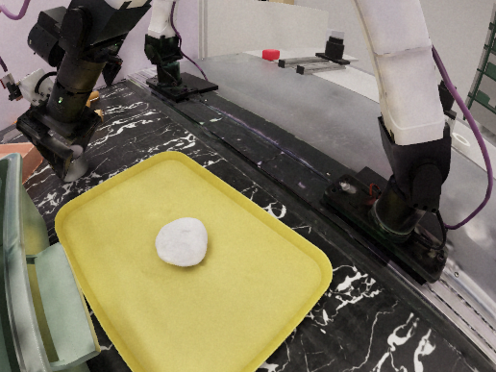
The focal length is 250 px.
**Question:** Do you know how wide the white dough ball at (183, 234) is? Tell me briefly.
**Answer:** 5.6 cm or so.

